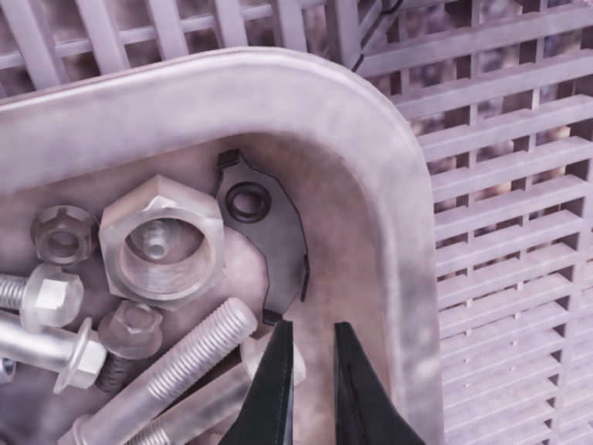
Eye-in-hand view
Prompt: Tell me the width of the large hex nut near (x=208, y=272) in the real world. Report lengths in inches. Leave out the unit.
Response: 1.0

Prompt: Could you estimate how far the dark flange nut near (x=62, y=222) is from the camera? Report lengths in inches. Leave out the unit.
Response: 3.7

